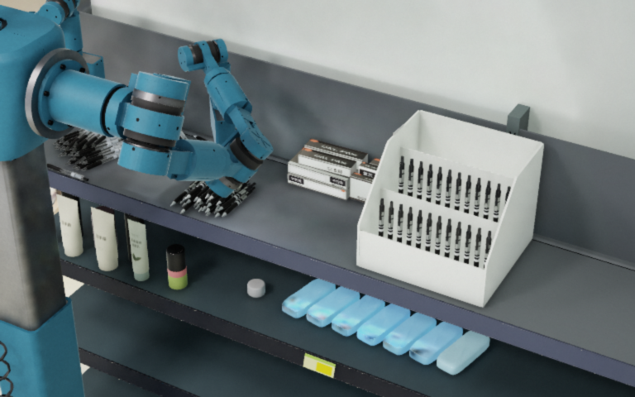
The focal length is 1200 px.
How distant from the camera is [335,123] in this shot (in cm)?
282.7

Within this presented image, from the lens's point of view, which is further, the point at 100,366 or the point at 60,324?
the point at 100,366

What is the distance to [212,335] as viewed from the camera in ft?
10.697

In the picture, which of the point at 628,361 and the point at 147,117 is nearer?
the point at 147,117

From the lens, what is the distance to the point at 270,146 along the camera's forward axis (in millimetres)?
2554

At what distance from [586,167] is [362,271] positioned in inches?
20.68

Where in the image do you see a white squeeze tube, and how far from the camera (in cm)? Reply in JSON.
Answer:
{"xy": [101, 222], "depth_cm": 296.0}

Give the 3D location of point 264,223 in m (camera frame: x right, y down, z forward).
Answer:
(-0.121, 0.057, 2.723)

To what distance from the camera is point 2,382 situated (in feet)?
9.043

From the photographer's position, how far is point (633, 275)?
2.563 metres

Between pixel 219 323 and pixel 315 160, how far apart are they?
1.496 feet

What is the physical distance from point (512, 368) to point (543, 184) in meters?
0.432

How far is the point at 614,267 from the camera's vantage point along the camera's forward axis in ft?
8.490

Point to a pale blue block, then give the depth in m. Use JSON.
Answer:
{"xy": [478, 345], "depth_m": 2.746}

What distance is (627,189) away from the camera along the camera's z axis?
252.1 cm

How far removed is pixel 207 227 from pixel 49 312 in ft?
1.308

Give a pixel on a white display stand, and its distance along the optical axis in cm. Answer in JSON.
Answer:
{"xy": [462, 210], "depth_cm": 260.6}

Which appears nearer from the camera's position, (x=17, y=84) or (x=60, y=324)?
(x=17, y=84)

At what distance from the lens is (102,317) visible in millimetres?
3324

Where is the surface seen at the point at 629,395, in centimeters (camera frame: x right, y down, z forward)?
(69.0, 43.6, 264.8)
